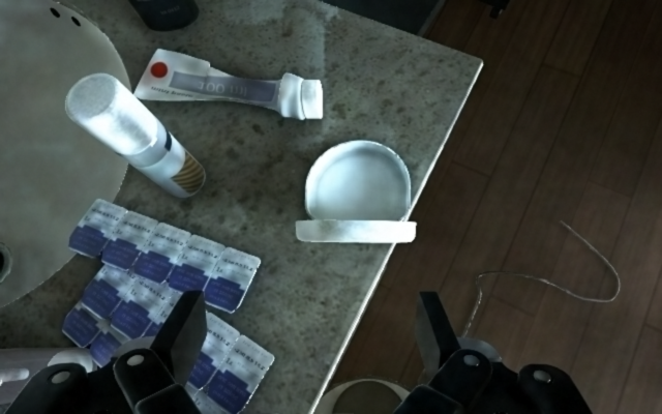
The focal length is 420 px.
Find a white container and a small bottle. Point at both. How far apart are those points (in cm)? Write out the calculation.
White container: at (348, 172), depth ≈ 33.4 cm
Small bottle: at (163, 154), depth ≈ 28.3 cm
Difference in the image plane ≈ 12.8 cm
Depth difference = 33.4 - 28.3 = 5.1 cm
Total distance = √(difference in the image plane² + depth difference²) = √(12.8² + 5.1²) = 13.8 cm
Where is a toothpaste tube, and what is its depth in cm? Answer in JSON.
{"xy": [176, 76], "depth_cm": 36.9}
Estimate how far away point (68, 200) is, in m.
0.512
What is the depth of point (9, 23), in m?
0.499
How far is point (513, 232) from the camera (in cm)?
119.3
